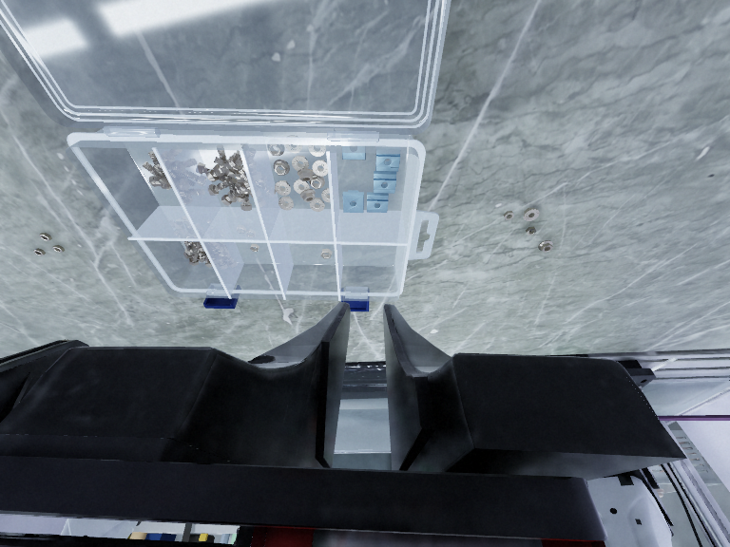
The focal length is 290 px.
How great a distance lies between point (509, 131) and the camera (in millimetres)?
190

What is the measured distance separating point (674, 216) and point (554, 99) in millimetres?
158

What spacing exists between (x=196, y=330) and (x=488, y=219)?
0.358 m

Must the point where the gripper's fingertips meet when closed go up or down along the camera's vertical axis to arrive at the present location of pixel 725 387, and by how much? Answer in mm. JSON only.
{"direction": "down", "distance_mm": 167}

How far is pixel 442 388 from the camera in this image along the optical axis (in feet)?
0.131

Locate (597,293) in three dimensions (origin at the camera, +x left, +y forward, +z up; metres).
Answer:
(-0.241, 0.305, -0.021)

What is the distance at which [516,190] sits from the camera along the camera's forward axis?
22.0 centimetres

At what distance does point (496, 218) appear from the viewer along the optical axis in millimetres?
239

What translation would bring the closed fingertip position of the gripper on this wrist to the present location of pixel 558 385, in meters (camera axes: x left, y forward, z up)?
(-0.021, -0.111, 0.001)

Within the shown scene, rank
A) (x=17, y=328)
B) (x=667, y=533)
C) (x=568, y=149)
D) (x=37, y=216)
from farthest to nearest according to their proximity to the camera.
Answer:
(x=17, y=328)
(x=667, y=533)
(x=37, y=216)
(x=568, y=149)

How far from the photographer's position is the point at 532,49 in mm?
159

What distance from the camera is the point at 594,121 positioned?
18.4 cm

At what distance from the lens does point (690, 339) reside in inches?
14.40

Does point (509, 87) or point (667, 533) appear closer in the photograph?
point (509, 87)

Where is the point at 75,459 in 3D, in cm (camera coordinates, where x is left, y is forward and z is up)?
(2.7, 2.8, -1.8)

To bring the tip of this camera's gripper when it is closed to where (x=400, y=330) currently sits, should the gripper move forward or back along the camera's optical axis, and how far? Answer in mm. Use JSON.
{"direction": "back", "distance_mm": 41}

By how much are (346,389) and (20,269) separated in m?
0.417

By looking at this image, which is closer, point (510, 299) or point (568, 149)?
point (568, 149)

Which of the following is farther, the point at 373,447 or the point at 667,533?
the point at 373,447

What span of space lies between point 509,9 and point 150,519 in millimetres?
216

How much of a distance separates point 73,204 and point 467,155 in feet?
1.006

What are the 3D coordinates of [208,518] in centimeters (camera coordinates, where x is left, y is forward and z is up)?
(1.3, 2.5, -2.1)

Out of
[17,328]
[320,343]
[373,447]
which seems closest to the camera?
[320,343]

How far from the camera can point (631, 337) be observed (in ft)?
1.196

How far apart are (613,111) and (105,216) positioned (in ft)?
1.236

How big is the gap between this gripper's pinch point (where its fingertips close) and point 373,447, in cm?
80.8

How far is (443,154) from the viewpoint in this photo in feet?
0.659
